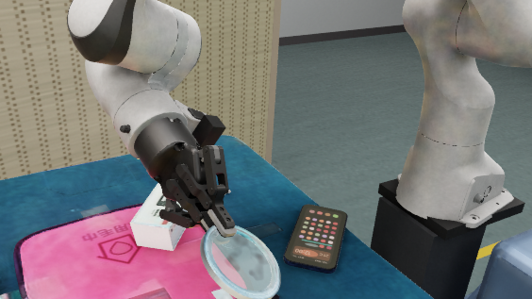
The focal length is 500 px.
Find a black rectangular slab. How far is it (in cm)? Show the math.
Location: (321, 246)
Endpoints: (291, 232), (342, 244)
Apparent span = sqrt((342 - 291)^2 + (244 - 232)^2) = 52 px
True span: about 8.4 cm
Depth = focal length * true span / apparent span = 500 * 8.4 / 52 = 80.8 cm
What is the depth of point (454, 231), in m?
0.857
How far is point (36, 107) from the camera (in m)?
1.422
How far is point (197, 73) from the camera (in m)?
1.741
